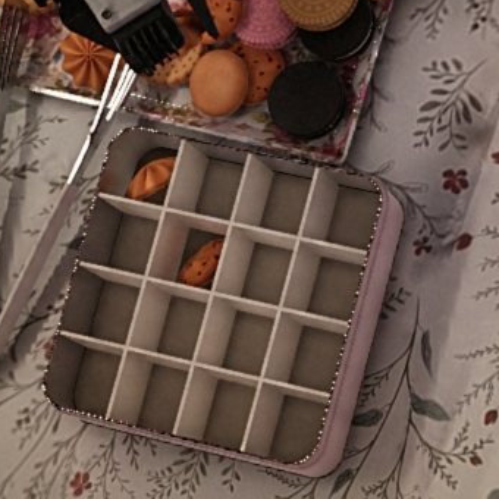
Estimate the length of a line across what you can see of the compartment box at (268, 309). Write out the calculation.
Actual span ≈ 19.5 cm
Edges: (76, 260), (374, 337)
Span in pixels = sqrt((374 - 76)^2 + (337 - 260)^2) = 308 px
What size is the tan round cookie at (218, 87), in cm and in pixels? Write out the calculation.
Actual span ≈ 4.3 cm
Edges: (218, 49), (218, 117)
Span in pixels = 117 - 49 = 68 px
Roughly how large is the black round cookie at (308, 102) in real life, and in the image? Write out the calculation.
Actual span ≈ 5.0 cm
Edges: (279, 73), (335, 129)
Span in pixels = sqrt((335 - 279)^2 + (129 - 73)^2) = 79 px
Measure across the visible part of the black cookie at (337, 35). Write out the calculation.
Actual span ≈ 4.8 cm
Edges: (309, 52), (375, 14)
Span in pixels = sqrt((375 - 309)^2 + (52 - 14)^2) = 76 px
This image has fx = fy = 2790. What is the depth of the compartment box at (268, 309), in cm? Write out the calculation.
Depth = focal length * actual span / span in pixels = 2790 * 19.5 / 308 = 176.6 cm
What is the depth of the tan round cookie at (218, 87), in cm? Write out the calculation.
Depth = focal length * actual span / span in pixels = 2790 * 4.3 / 68 = 176.4 cm
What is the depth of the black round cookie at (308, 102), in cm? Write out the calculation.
Depth = focal length * actual span / span in pixels = 2790 * 5.0 / 79 = 176.6 cm
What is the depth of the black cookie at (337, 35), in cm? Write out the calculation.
Depth = focal length * actual span / span in pixels = 2790 * 4.8 / 76 = 176.2 cm
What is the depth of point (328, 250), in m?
1.706
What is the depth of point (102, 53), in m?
1.783
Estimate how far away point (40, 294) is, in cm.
178.3
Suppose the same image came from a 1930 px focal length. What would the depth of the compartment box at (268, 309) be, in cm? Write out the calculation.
Depth = focal length * actual span / span in pixels = 1930 * 19.5 / 308 = 122.2 cm
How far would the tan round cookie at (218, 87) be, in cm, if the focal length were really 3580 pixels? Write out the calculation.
Depth = focal length * actual span / span in pixels = 3580 * 4.3 / 68 = 226.4 cm
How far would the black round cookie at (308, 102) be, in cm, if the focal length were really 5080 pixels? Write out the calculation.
Depth = focal length * actual span / span in pixels = 5080 * 5.0 / 79 = 321.5 cm
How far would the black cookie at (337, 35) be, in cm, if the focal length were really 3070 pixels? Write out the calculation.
Depth = focal length * actual span / span in pixels = 3070 * 4.8 / 76 = 193.9 cm
